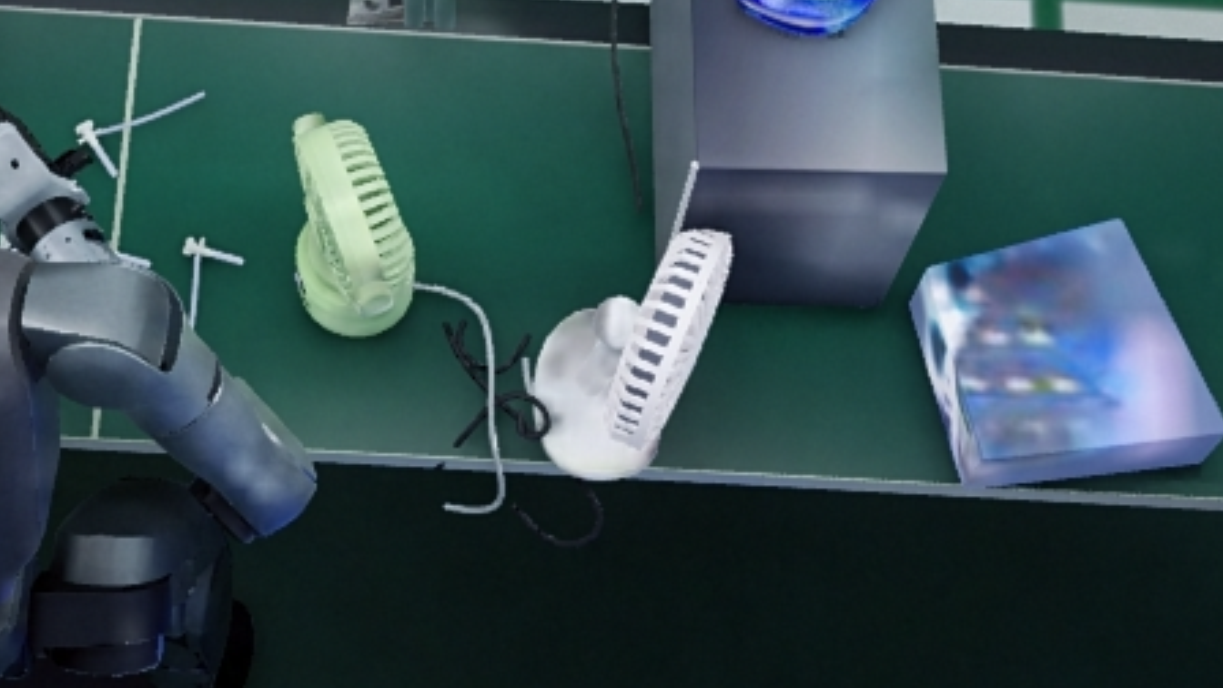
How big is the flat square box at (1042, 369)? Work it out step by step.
Real span ~ 18.6 cm
Edges: (936, 397), (1179, 335)
Apparent span = sqrt((1179 - 936)**2 + (397 - 335)**2) = 251 px
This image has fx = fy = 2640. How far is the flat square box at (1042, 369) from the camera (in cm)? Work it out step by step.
Distance from the camera = focal length * real span / apparent span = 2640 * 18.6 / 251 = 195.6 cm
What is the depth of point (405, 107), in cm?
209.2
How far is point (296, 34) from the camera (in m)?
2.113
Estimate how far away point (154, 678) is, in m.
2.406
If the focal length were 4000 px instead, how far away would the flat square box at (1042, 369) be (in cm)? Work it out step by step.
Distance from the camera = focal length * real span / apparent span = 4000 * 18.6 / 251 = 296.4 cm
